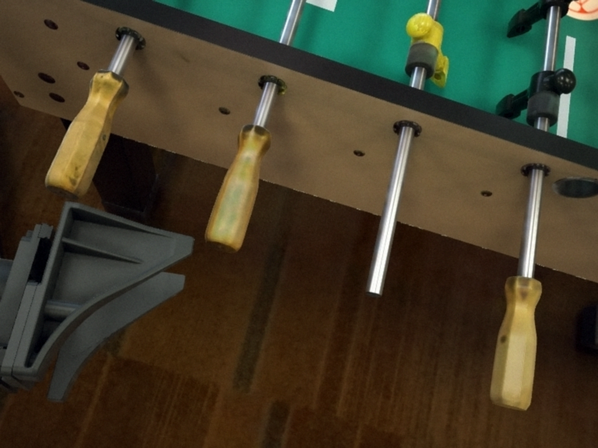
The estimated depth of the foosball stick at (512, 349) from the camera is 19.1 inches.
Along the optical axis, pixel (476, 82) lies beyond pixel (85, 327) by 11.8 inches.
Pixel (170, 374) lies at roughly 47.2 inches from the camera.
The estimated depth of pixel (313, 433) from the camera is 47.9 inches.
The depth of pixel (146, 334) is 47.8 inches.
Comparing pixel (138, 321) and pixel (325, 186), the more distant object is pixel (138, 321).
